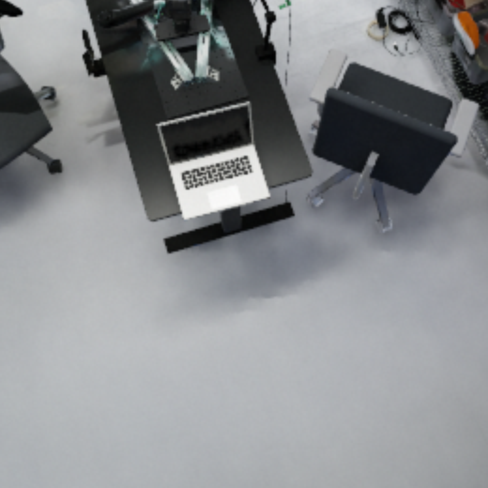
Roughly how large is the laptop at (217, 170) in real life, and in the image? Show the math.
Real span ≈ 33.9 cm
Opposite edges: (202, 112), (228, 210)
Span in the image = √((228 − 202)² + (210 − 112)²) = 101 px
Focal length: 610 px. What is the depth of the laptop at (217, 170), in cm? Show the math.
Distance = focal length × real span / span in the image = 610 × 33.9 / 101 = 204.7 cm
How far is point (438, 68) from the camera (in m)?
2.971
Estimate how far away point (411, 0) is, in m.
3.224
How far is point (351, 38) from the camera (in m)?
3.136
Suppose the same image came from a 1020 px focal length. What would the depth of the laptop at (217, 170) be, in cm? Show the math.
Distance = focal length × real span / span in the image = 1020 × 33.9 / 101 = 342.4 cm
